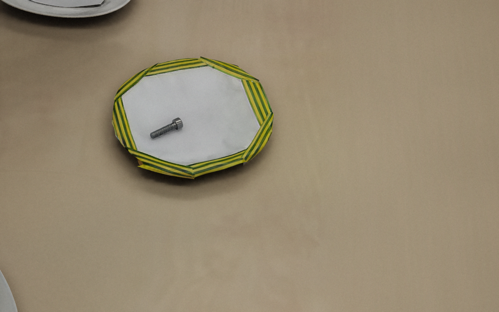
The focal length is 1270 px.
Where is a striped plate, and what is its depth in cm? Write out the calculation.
Pixel: (235, 100)
Opposite edges: (116, 137), (266, 95)
Size in pixels = sqrt((266 - 116)^2 + (137 - 95)^2) = 156 px
Physical size: about 14.3 cm
Depth = focal length * physical size / size in pixels = 1270 * 14.3 / 156 = 116.4 cm
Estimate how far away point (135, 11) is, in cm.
127.3
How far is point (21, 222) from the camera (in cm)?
108.5
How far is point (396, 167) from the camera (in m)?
1.139
